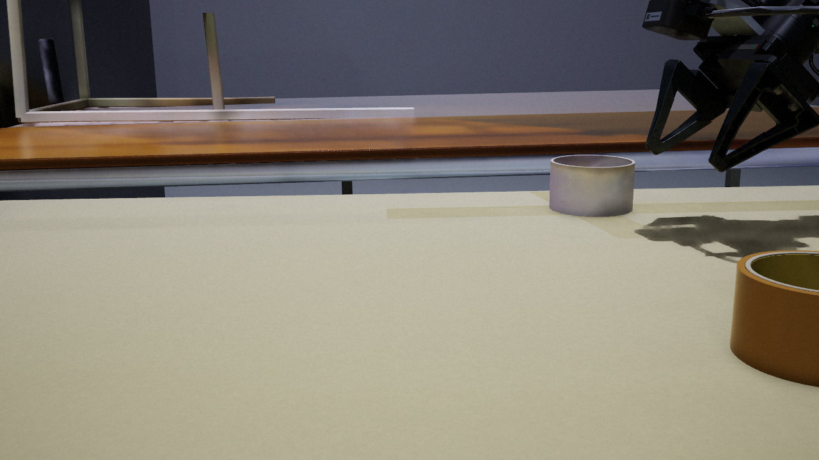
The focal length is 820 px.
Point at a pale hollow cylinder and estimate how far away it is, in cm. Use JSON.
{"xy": [602, 189], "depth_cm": 78.2}
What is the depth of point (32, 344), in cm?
48.0
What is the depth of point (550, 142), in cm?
134.1
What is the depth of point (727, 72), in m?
0.672
